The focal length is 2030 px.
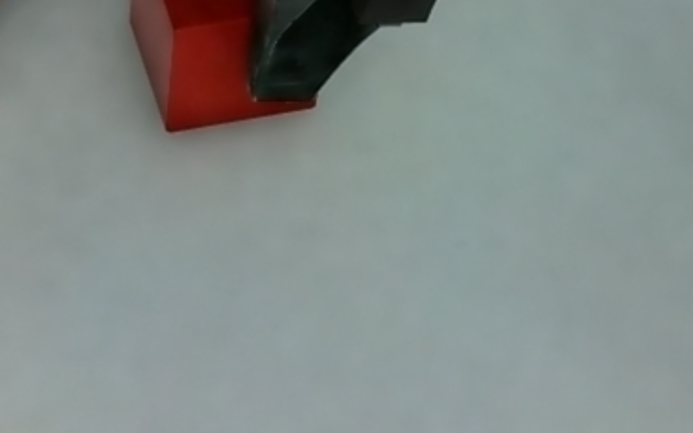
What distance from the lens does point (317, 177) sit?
0.63 m

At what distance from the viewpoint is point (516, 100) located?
66.2cm

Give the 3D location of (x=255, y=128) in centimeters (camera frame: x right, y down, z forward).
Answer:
(-2.9, -2.8, 64.3)

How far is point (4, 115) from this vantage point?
0.64 m

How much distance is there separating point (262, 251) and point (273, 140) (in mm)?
43

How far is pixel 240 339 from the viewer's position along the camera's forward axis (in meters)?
0.60

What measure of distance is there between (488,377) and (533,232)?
0.184ft

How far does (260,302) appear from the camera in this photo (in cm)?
60.4

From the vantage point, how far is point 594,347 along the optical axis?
1.994 ft

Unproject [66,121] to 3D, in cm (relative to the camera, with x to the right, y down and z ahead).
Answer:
(-8.8, -3.0, 63.7)

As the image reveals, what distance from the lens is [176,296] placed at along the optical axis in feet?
1.98

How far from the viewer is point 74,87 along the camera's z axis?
2.118 ft

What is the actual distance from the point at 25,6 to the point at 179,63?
80 millimetres

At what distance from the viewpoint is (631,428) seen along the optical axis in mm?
592

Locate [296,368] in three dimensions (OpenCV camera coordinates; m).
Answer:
(-0.015, 0.044, 0.592)
